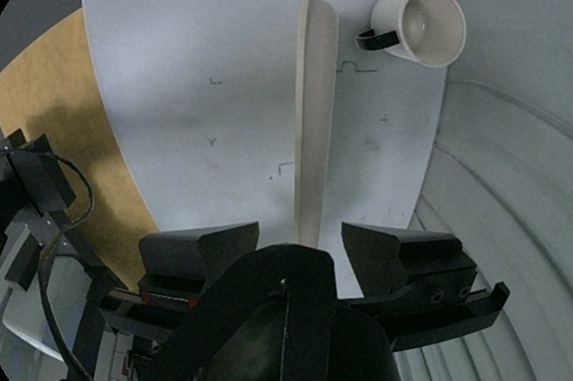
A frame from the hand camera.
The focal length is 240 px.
left or right to line up w/ the spot at <138, 79>? -> left
the move, not forward, that aims the claw at the cream mug? Measure in cm. -> right by 15.0cm and up by 21.2cm
How far does the hand have to reach forward to get level with the cream mug? Measure in cm. -> 15.9cm
How far forward is the spot at <231, 190>, measured from the fingertips along where the gripper points? Measure in cm. -> 22.0cm
left/right distance from the fingertips to the spot at <231, 190>
Measure in cm. -> left by 11.4cm
